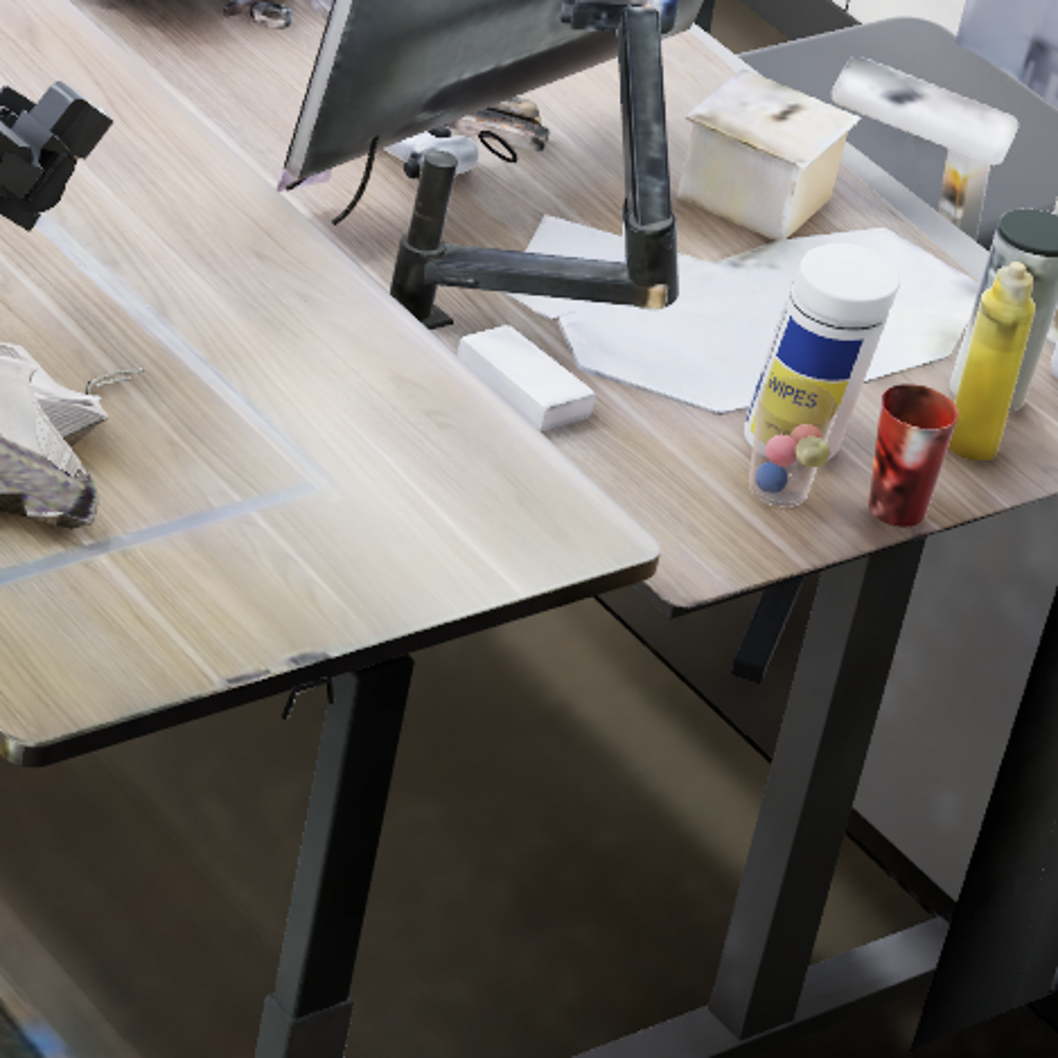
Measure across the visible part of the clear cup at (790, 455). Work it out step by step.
Real size ≈ 13.0 cm
Edges: (784, 507), (800, 379)
Apparent size = √((800 - 784)² + (507 - 379)²) = 129 px
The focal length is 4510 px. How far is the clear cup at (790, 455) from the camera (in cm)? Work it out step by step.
Depth = focal length × real size / apparent size = 4510 × 13.0 / 129 = 454.5 cm
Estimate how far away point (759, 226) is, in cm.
497.2
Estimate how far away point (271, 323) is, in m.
4.567
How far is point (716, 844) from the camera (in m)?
5.390
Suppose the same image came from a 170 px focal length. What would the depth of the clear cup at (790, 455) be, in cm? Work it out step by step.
Depth = focal length × real size / apparent size = 170 × 13.0 / 129 = 17.1 cm
